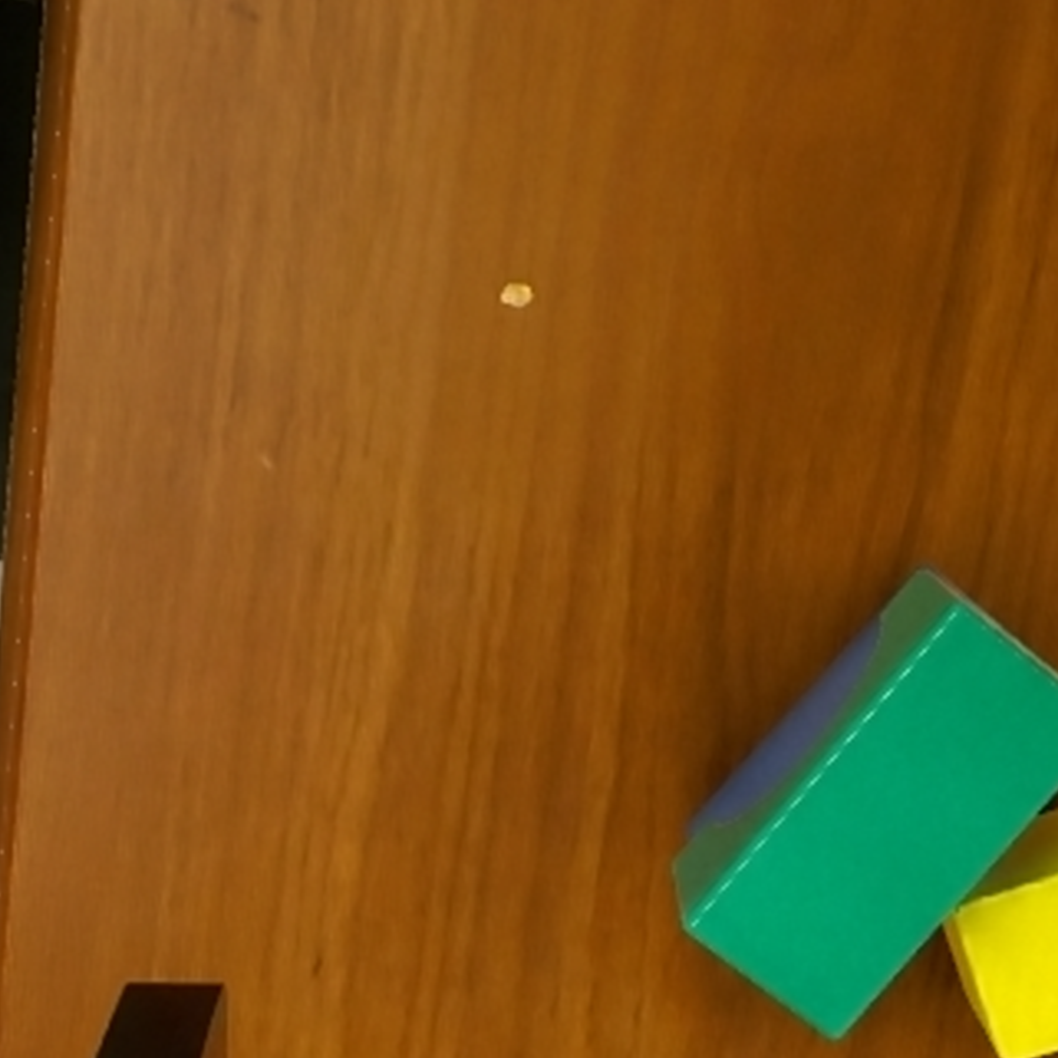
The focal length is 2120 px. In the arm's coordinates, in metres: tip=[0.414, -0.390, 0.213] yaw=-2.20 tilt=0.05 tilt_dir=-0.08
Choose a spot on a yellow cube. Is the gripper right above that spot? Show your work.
Yellow cube: pixel (1053, 980)
Spot straight below the gripper: (648, 603)
Offset right in the picture ≈ 0.063 m
Offset up in the picture ≈ -0.052 m
Picture right, in the arm's axes = (cos(yaw), sin(yaw)) = (cos(-2.20), sin(-2.20)) = (-0.589, -0.808)
Picture up, in the arm's axes = (-sin(yaw), cos(yaw)) = (0.808, -0.589)
Move = offset right × picture right + offset up × picture up = 0.063 × (-0.589, -0.808) + (-0.052) × (0.808, -0.589) = (-0.079, -0.020) m
Target = tip + move = (0.414, -0.390) + (-0.079, -0.020) = (0.335, -0.410) m
Length of the move = √((-0.079)² + (-0.020)²) = 0.081 m
Lined up (within 0.02 m)? 0.081 ≥ 0.02, so no
